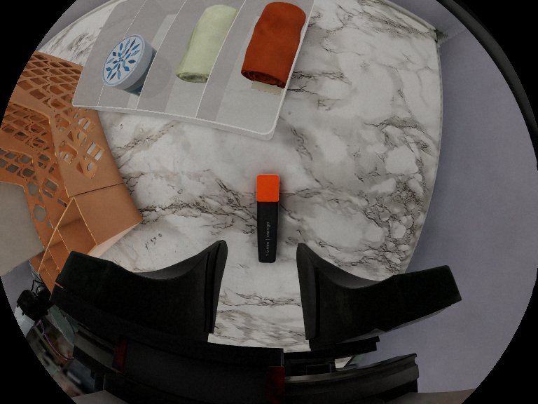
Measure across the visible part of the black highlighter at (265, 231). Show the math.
Physical span: about 2.3 cm
Edges: (257, 231), (278, 231)
Span in the image = 278 - 257 = 21 px
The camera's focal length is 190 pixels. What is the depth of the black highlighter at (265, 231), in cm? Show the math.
Depth = focal length * physical span / span in the image = 190 * 2.3 / 21 = 20.8 cm
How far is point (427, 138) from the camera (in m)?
0.197
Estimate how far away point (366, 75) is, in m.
0.183
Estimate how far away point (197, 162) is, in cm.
21.2
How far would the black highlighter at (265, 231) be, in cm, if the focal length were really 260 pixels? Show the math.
Depth = focal length * physical span / span in the image = 260 * 2.3 / 21 = 28.5 cm
